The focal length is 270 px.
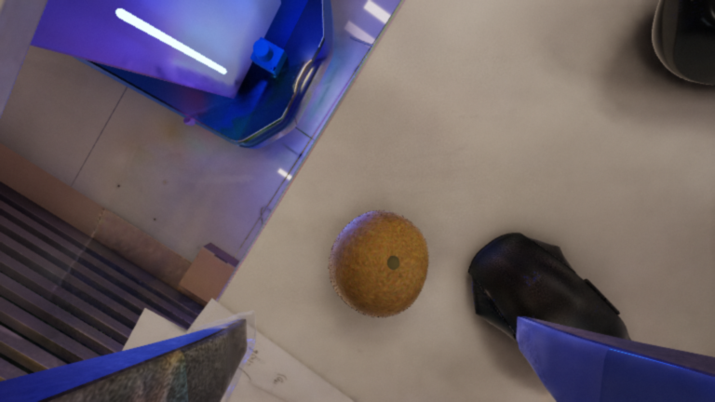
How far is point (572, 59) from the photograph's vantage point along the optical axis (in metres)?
0.173

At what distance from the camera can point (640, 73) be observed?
174 millimetres

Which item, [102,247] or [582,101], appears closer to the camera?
[582,101]

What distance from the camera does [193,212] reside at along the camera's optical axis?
36.82 inches

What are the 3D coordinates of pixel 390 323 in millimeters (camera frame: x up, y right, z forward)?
(-88, 24, 194)

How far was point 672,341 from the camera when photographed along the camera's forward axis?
0.635 feet

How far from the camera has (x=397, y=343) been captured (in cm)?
19.5

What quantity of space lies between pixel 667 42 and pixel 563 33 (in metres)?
0.049

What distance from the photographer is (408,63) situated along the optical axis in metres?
0.174

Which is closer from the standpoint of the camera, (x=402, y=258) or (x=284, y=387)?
(x=402, y=258)

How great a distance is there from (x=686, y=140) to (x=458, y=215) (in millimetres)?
157

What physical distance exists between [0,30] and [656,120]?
0.438 metres

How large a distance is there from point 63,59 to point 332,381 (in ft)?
4.307

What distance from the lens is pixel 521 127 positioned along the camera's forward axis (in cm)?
17.8

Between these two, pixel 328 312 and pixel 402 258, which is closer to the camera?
pixel 402 258

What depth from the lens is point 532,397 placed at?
199mm

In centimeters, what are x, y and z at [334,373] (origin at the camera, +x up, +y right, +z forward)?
(-12.7, -1.7, 19.8)

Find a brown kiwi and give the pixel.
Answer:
(386, 265)
